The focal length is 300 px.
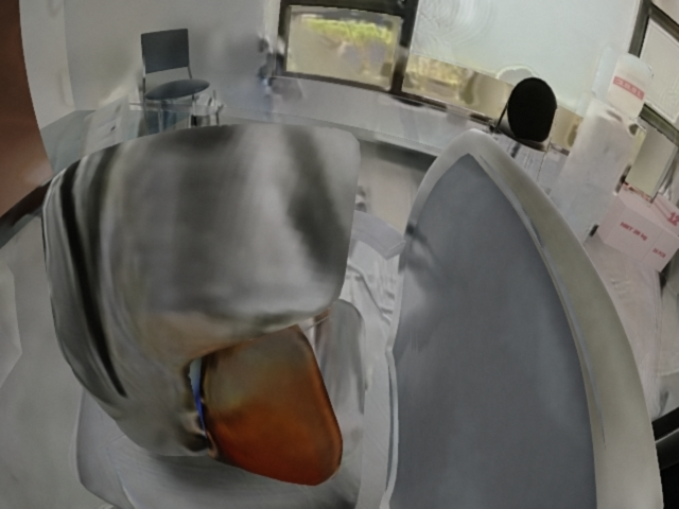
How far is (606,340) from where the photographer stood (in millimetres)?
97

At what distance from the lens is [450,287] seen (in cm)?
31.0

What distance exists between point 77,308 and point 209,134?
13.0 cm

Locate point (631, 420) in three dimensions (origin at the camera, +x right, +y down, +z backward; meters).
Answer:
(0.115, 0.065, -0.066)

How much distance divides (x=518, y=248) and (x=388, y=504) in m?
0.417

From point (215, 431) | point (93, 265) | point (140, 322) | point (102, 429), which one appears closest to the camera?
point (93, 265)

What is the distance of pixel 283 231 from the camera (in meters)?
0.119

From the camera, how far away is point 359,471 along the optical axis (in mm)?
358

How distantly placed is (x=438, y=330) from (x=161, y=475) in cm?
41.7

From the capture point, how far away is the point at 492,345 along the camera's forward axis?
0.683 feet

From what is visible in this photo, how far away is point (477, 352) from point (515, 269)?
7.9cm

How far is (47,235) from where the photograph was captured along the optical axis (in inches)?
4.50

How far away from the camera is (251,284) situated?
12.8cm

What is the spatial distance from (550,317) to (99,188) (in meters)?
0.244

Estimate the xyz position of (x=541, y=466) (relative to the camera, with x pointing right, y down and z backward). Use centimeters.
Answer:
(10.8, 11.3, -10.8)

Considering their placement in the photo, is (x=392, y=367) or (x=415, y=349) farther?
(x=392, y=367)

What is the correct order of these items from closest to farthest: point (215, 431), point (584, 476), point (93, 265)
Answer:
point (584, 476)
point (93, 265)
point (215, 431)

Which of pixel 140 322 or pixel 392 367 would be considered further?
pixel 392 367

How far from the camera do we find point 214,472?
307mm

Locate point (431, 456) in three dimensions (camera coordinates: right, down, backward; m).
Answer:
(0.097, 0.213, -0.260)

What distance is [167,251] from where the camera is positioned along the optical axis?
0.379ft

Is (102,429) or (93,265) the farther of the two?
(102,429)

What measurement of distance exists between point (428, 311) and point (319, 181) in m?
0.303
